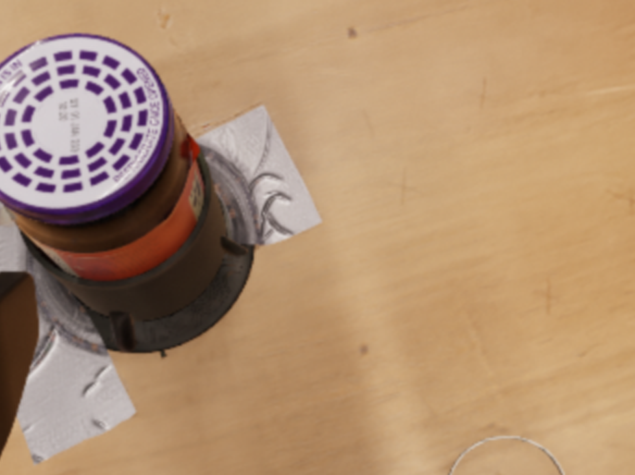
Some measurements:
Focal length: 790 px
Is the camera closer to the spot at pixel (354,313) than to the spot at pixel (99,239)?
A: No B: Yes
A

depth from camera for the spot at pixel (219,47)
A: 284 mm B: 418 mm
B

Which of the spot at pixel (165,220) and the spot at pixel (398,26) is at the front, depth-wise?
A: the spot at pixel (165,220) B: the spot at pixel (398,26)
A

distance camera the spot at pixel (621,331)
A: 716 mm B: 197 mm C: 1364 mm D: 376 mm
D

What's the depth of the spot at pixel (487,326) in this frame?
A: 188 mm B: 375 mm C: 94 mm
B

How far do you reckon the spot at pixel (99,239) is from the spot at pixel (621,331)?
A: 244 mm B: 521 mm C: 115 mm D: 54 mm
A

